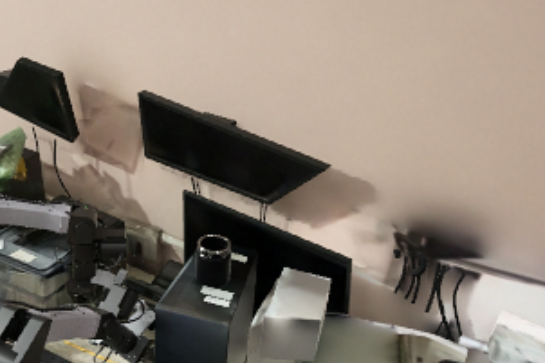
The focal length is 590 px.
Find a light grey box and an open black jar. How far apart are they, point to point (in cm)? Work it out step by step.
Light grey box: pixel (293, 335), depth ≈ 122.9 cm
Open black jar: pixel (210, 260), depth ≈ 125.8 cm
Offset in the image plane ≈ 23.0 cm
Depth offset = 125.8 − 122.9 = 2.9 cm
Distance = √(offset in the image plane² + depth offset²) = √(23.0² + 2.9²) = 23.2 cm
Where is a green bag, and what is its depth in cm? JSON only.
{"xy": [17, 138], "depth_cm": 176.2}
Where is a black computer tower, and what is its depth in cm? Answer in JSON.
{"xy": [201, 338], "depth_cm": 122.0}
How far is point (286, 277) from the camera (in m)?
1.344
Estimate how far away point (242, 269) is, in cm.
136.0
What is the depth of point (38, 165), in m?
1.807
